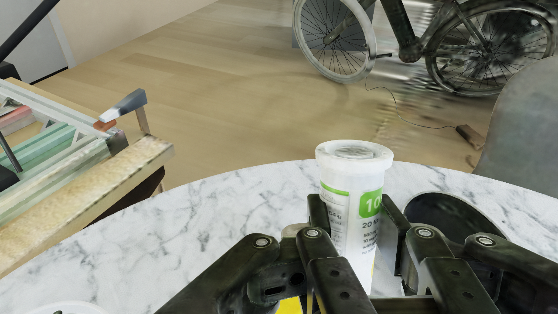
Can you tell if the surface at (437, 204) is closer to the camera than the surface at (407, 168)? Reply YES or NO. YES
Tell me how far into the scene the surface at (472, 257) sits, measured from the camera. 4.5 inches
Of the surface at (452, 282) and the charger near (469, 135), is the latter farther from the camera? Reply YES or NO. YES
Find out if the bicycle near (394, 8) is farther than 110 inches from the camera
Reply YES or NO. NO
What's the camera depth reading for the surface at (412, 216)? 17.8 inches
How far is the surface at (45, 287) from where the picture was taken? 14.8 inches
how far between the bicycle near (394, 8) and the charger near (469, 135) 32.0 inches
